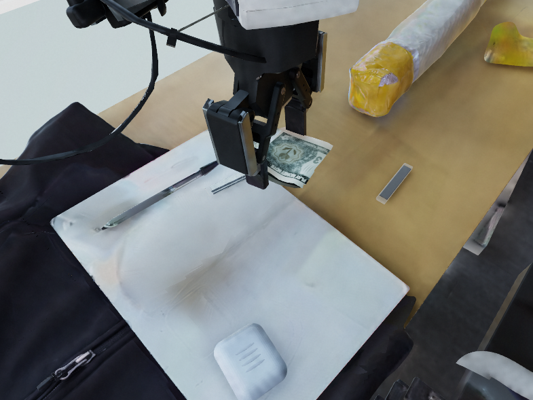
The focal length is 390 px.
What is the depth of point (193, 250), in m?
0.373
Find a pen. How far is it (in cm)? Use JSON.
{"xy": [116, 221], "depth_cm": 38.3}
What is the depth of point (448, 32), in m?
0.560
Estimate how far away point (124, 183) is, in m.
0.419
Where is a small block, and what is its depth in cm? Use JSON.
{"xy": [245, 362], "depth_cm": 29.2}
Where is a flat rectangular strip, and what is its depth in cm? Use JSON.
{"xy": [230, 183], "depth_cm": 42.2}
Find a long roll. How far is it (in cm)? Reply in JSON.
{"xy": [435, 16], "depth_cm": 57.1}
